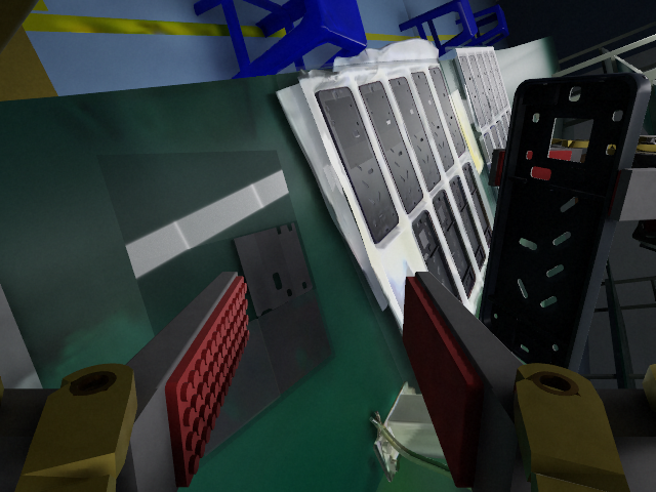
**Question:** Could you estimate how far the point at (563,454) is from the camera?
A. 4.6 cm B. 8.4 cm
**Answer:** A. 4.6 cm

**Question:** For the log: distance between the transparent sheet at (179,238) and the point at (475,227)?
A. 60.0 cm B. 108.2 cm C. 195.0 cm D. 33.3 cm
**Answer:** A. 60.0 cm

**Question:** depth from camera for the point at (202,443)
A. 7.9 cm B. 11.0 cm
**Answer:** A. 7.9 cm

